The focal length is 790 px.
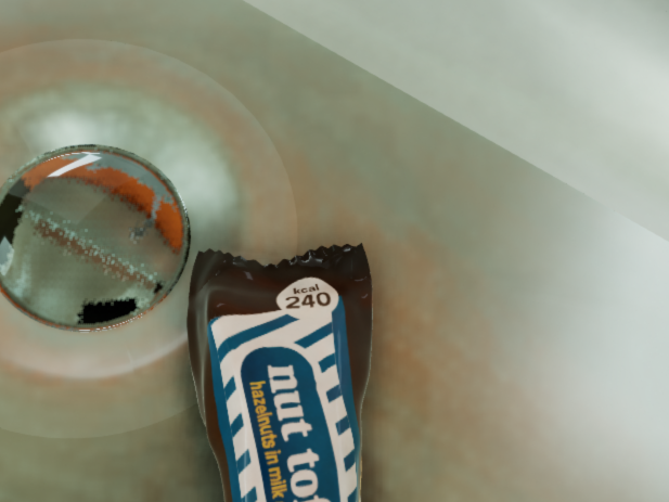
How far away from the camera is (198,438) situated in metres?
0.157

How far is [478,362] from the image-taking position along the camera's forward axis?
173mm

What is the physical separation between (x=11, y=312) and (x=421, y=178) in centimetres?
9.6

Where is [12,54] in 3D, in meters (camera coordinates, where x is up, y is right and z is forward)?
(0.045, -0.074, 0.178)

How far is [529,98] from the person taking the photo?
0.644 feet

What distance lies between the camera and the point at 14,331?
16.2 centimetres

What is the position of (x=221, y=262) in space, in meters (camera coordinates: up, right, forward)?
(-0.002, -0.022, 0.150)

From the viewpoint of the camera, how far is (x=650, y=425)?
0.575ft

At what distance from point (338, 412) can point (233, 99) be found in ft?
0.276

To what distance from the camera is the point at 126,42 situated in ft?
0.608

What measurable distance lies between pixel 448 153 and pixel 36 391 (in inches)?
4.18

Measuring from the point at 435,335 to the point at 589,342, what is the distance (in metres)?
0.035

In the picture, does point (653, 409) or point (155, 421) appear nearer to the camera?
point (155, 421)

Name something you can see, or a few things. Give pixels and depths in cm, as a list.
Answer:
- snack bar (290, 329): 14.1 cm

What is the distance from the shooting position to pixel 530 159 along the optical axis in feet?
0.634

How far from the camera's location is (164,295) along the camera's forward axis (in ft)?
0.570

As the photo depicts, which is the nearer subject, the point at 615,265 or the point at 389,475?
the point at 389,475
